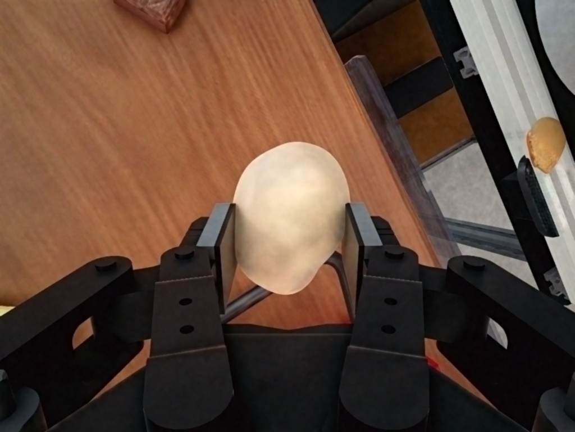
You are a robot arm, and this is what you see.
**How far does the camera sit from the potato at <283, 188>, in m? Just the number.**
0.148

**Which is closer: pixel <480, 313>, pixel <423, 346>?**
pixel <423, 346>

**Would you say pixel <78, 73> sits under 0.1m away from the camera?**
Nope.

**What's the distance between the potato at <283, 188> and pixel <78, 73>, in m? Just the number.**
0.154

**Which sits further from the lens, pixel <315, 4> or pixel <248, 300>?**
pixel <315, 4>

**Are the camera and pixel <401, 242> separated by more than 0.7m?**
Nope.

